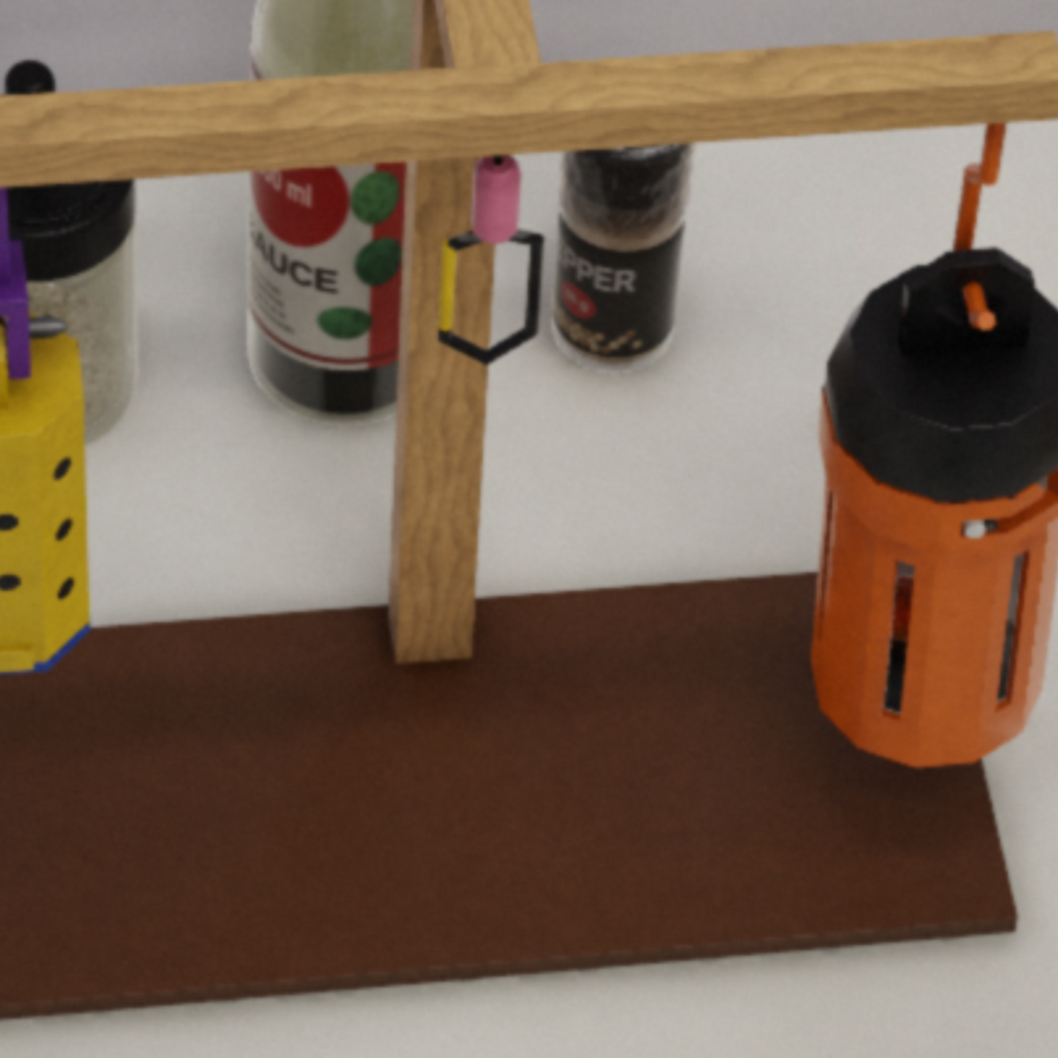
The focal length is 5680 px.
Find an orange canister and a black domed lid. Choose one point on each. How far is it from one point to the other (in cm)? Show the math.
Orange canister: pixel (985, 649), depth: about 165.5 cm
Black domed lid: pixel (922, 413), depth: about 158.2 cm
Difference in the image plane: about 7.2 cm
Depth difference = 165.5 - 158.2 = 7.3 cm
Straight-line distance = sqrt(difference in the image plane^2 + depth difference^2) = sqrt(7.2^2 + 7.3^2) = 10.3 cm
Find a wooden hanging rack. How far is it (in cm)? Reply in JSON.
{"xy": [48, 809], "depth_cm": 173.0}
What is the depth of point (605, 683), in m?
1.776
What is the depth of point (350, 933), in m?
1.708
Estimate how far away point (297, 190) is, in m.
1.768
